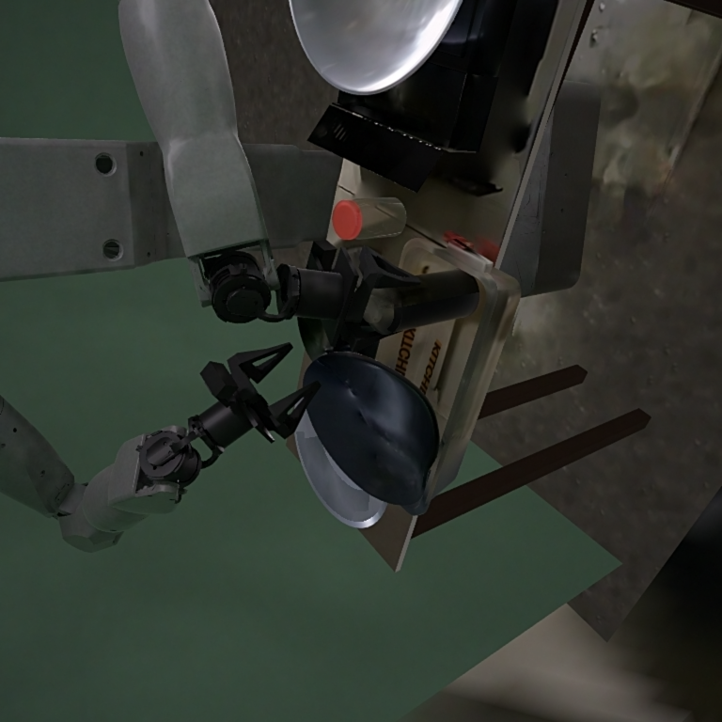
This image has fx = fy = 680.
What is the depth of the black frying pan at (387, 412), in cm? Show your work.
Physical span ≈ 23.9 cm
Edge pixels: (312, 362), (427, 476)
Span in pixels = √((427 − 312)² + (476 − 362)²) = 162 px
Distance from the camera = focal length × physical span / span in pixels = 680 × 23.9 / 162 = 100.3 cm
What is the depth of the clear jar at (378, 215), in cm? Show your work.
Physical span ≈ 5.8 cm
Edge pixels: (378, 197), (380, 237)
Span in pixels = √((380 − 378)² + (237 − 197)²) = 40 px
Distance from the camera = focal length × physical span / span in pixels = 680 × 5.8 / 40 = 98.6 cm
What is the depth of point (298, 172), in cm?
123.8
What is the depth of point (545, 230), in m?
1.589
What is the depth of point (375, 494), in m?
1.025
